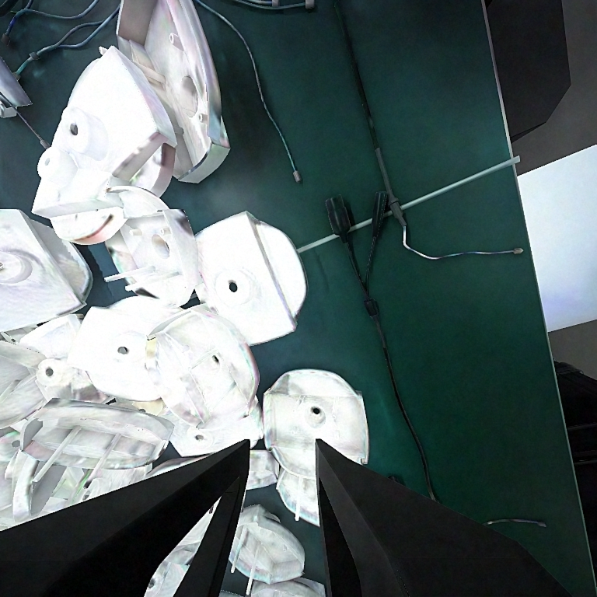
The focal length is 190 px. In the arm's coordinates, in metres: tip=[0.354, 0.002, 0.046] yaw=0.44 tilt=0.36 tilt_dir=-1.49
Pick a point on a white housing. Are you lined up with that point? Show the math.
White housing: at (107, 132)
Spot straight below the gripper: (306, 338)
Gap right in the image ≈ -0.149 m
Gap up in the image ≈ 0.182 m
Image right, in the arm's axes = (cos(yaw), sin(yaw)) = (cos(0.44), sin(0.44)) = (0.905, 0.426)
Image up, in the arm's axes = (-sin(yaw), cos(yaw)) = (-0.426, 0.905)
Move = gap right · image right + gap up · image up = -0.149 · (0.905, 0.426) + 0.182 · (-0.426, 0.905) = (-0.212, 0.101) m
New position = tip + move = (0.354, 0.002) + (-0.212, 0.101) = (0.142, 0.103) m
Length of the move = √((-0.212)² + 0.101²) = 0.235 m
Lined up (within 0.02 m)? 0.235 ≥ 0.02, so no
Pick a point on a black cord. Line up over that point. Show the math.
Black cord: at (338, 227)
Spot straight below the gripper: (306, 338)
Gap right in the image ≈ 0.029 m
Gap up in the image ≈ 0.116 m
Image right, in the arm's axes = (cos(yaw), sin(yaw)) = (cos(0.44), sin(0.44)) = (0.905, 0.426)
Image up, in the arm's axes = (-sin(yaw), cos(yaw)) = (-0.426, 0.905)
Move = gap right · image right + gap up · image up = 0.029 · (0.905, 0.426) + 0.116 · (-0.426, 0.905) = (-0.023, 0.117) m
New position = tip + move = (0.354, 0.002) + (-0.023, 0.117) = (0.331, 0.119) m
Length of the move = √((-0.023)² + 0.117²) = 0.119 m
Lined up already (within 0.02 m)? 0.119 ≥ 0.02, so no
